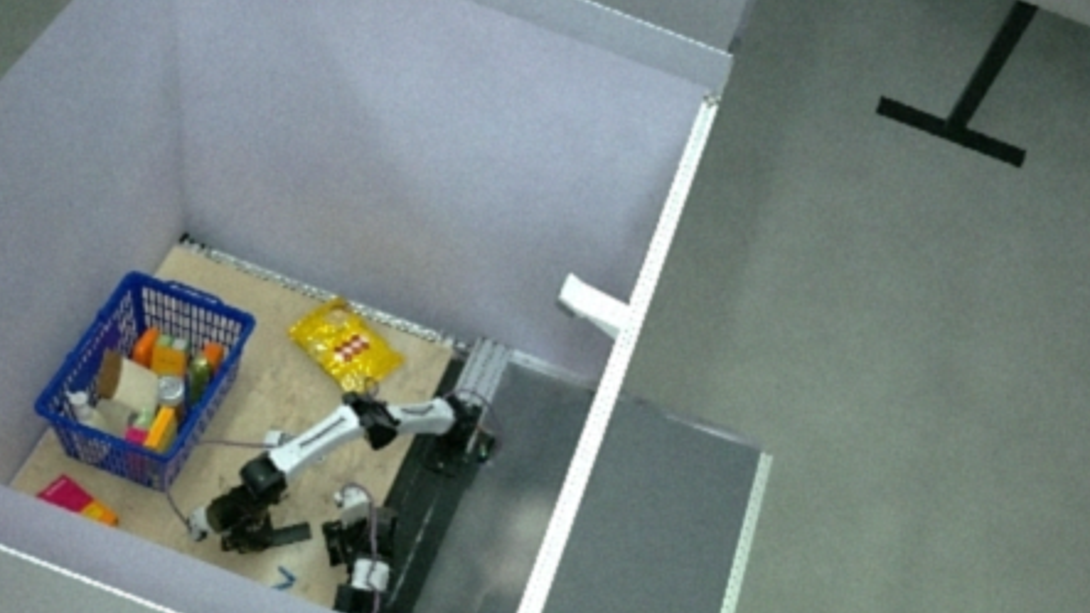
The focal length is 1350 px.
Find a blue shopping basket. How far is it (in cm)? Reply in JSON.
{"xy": [139, 279], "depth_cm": 286.3}
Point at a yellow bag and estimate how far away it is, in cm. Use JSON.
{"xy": [360, 358], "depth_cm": 306.6}
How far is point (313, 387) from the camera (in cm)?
303.7
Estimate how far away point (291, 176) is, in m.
2.985
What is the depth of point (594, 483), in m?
3.040
